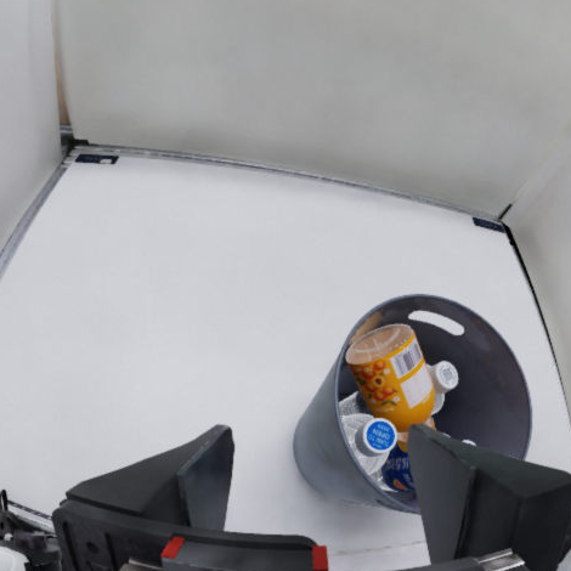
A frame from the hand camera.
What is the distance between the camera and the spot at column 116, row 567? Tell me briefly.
Around 54mm.

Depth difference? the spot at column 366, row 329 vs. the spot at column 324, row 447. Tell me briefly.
43mm farther.

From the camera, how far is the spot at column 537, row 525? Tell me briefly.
55mm, roughly.

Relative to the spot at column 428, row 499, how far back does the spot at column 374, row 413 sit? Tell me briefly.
Looks like 183mm.

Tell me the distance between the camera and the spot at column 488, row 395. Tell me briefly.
About 303mm.

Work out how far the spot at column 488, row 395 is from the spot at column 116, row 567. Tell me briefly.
Somewhere around 353mm.

